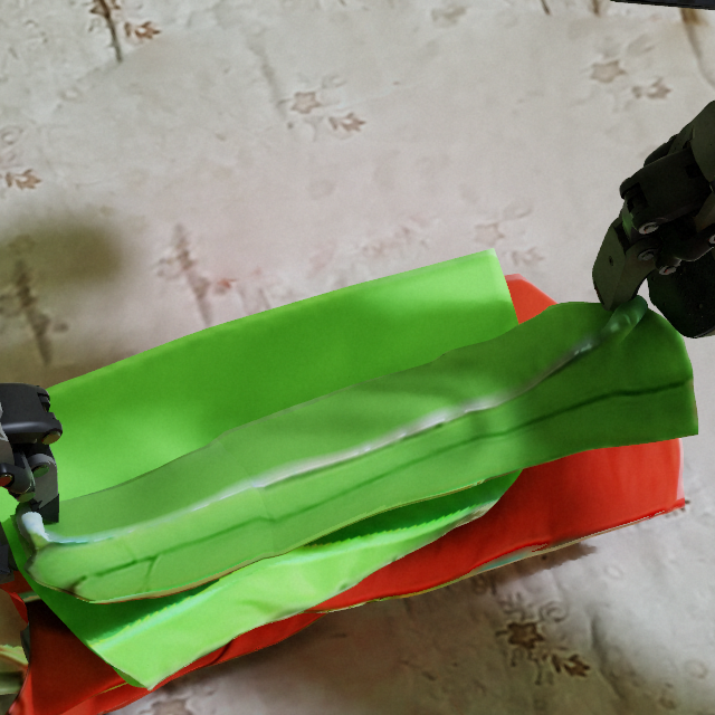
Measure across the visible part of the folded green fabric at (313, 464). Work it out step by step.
True size ≈ 30.2 cm
Endpoints: (24, 553), (686, 350)
Apparent size = √((686 - 24)² + (553 - 350)²) = 692 px
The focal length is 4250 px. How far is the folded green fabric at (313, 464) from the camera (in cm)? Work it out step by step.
Depth = focal length · true size / apparent size = 4250 · 30.2 / 692 = 185.5 cm
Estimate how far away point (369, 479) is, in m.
1.73
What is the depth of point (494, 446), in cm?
174.5
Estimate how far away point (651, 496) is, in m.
1.87
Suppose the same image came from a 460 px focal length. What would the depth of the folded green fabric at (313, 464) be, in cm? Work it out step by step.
Depth = focal length · true size / apparent size = 460 · 30.2 / 692 = 20.1 cm
